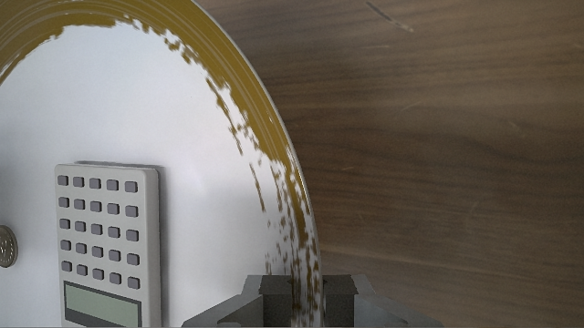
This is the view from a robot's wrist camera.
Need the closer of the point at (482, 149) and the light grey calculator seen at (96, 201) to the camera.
The light grey calculator seen at (96, 201)
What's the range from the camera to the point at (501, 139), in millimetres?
210 millimetres
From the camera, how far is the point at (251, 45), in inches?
10.6 inches
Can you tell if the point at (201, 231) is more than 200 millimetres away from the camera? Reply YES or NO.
NO
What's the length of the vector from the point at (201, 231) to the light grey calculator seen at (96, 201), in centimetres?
5.0 centimetres
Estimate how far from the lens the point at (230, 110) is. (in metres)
0.123 metres
